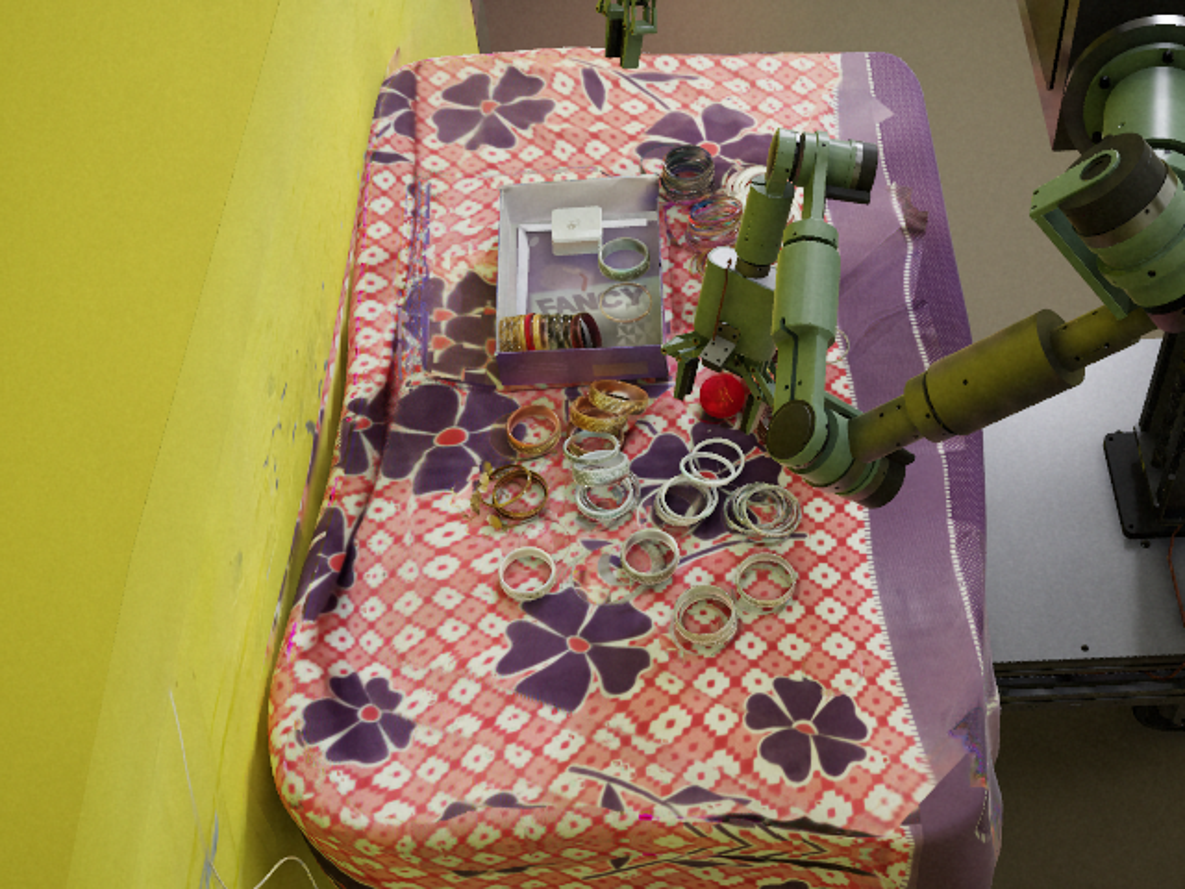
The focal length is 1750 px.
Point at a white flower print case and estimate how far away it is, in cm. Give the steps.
Position in the image: (565, 239)
Edge pixels: (551, 230), (601, 230)
Apparent size = 601 - 551 = 50 px
Actual size: about 6.4 cm
Distance from the camera = focal length * actual size / apparent size = 1750 * 6.4 / 50 = 224.0 cm
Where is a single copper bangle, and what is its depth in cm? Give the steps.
Position in the image: (515, 419)
Edge pixels: (505, 429), (561, 429)
Apparent size = 561 - 505 = 56 px
Actual size: about 6.8 cm
Distance from the camera = focal length * actual size / apparent size = 1750 * 6.8 / 56 = 212.5 cm
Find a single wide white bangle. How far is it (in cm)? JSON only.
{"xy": [519, 597], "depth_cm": 194.9}
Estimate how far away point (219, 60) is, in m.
1.75
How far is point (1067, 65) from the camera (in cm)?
164.4
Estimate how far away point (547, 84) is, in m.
2.46
